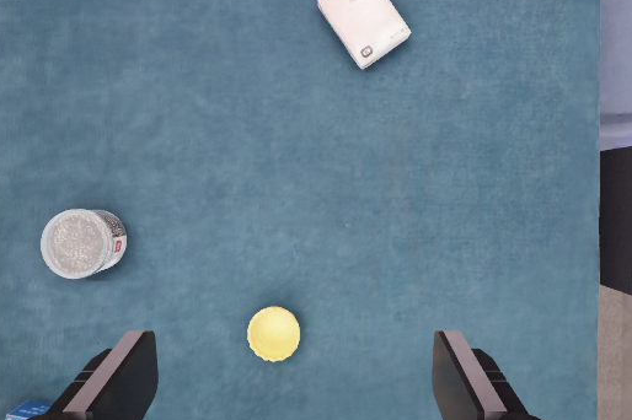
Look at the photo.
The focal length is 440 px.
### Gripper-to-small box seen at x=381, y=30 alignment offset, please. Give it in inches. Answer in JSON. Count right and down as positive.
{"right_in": 2.5, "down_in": -5.3}

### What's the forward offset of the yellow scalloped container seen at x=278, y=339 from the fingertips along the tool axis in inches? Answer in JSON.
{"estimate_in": 9.7}

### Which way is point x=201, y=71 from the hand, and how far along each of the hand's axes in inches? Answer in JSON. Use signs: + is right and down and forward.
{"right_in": -4.2, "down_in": -3.9, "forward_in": 12.1}

